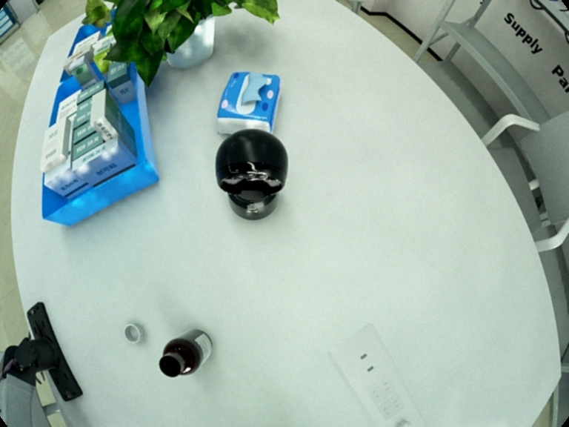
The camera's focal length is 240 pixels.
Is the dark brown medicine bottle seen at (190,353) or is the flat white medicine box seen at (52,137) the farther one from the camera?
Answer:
The flat white medicine box
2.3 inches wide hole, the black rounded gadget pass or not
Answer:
No
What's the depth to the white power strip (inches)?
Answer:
About 12.2 inches
